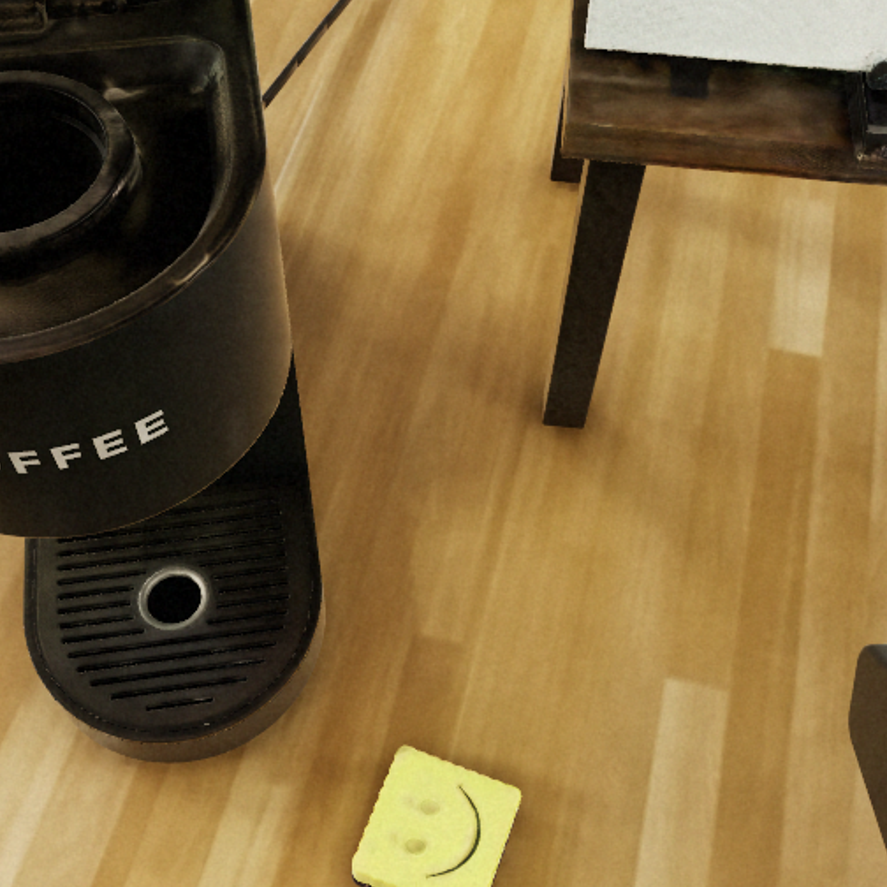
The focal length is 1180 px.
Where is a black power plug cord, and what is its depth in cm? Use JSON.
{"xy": [294, 60], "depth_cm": 66.2}
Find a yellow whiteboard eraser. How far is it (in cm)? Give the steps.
Position in the image: (425, 849)
Endpoints: (372, 813), (499, 862)
Span in pixels = sqrt((499 - 372)^2 + (862 - 813)^2) = 136 px
Real span: about 5.0 cm
Distance from the camera = focal length * real span / span in pixels = 1180 * 5.0 / 136 = 43.4 cm
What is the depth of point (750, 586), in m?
0.517
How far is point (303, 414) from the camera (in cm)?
55.9
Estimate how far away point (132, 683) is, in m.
0.457
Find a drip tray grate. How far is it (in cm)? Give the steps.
Position in the image: (153, 722)
Endpoints: (35, 633), (311, 598)
Span in pixels = sqrt((311 - 35)^2 + (633 - 598)^2) = 278 px
Real span: about 11.0 cm
Distance from the camera = focal length * real span / span in pixels = 1180 * 11.0 / 278 = 46.7 cm
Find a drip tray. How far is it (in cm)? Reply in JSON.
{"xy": [250, 718], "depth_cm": 45.5}
